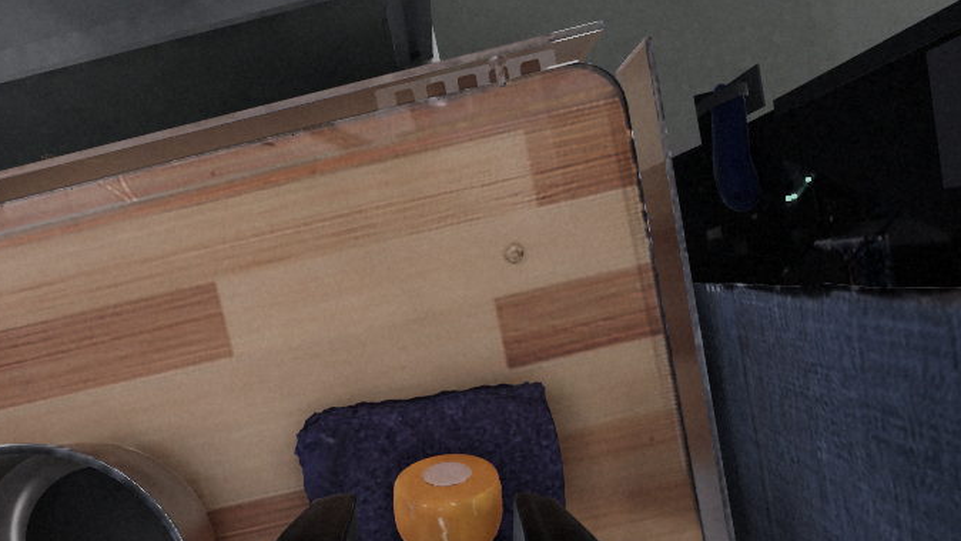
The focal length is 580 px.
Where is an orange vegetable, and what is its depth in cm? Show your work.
Location: (456, 537)
Opposite edges: (394, 518), (501, 518)
Size in the image = 501 - 394 = 107 px
True size ≈ 3.6 cm
Depth = focal length × true size / size in the image = 580 × 3.6 / 107 = 19.5 cm
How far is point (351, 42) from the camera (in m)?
0.721
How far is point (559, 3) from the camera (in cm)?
71.5
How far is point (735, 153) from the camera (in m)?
0.463
